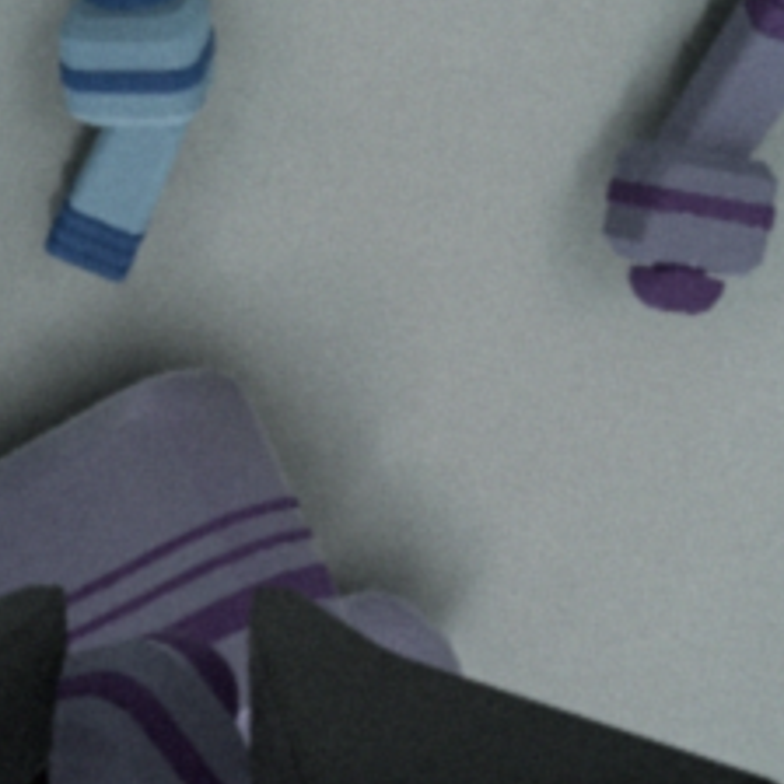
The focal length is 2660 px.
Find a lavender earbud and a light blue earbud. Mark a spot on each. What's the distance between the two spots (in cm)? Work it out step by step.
Lavender earbud: at (705, 166), depth: about 24.5 cm
Light blue earbud: at (141, 96), depth: about 24.9 cm
Offset in the image plane: about 5.3 cm
Depth offset = 24.9 - 24.5 = 0.4 cm
Distance = sqrt(offset in the image plane^2 + depth offset^2) = sqrt(5.3^2 + 0.4^2) = 5.3 cm
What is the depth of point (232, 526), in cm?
26.8
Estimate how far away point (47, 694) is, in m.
0.163
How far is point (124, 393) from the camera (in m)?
0.273
